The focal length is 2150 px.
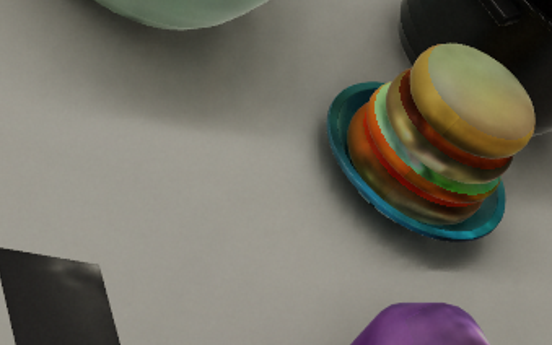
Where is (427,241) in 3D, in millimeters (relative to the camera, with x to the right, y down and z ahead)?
(70, 32, 990)

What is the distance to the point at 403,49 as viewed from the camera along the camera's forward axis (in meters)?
1.081

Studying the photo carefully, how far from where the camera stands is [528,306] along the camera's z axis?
3.277 feet

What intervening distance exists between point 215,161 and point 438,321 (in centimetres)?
14.1

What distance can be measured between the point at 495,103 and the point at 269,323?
0.154 metres

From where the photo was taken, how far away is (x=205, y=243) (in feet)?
2.986

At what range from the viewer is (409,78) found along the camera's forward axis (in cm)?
97.9

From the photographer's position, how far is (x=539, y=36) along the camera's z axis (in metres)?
1.018

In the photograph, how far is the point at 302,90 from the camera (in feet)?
3.328

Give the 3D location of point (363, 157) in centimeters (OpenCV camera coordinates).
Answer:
(4.0, -0.7, 97.6)

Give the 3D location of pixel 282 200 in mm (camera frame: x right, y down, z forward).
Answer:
(3, 13, 955)

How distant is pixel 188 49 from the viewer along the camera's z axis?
0.989 m

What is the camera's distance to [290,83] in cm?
101.3

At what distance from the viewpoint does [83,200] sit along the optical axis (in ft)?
2.913
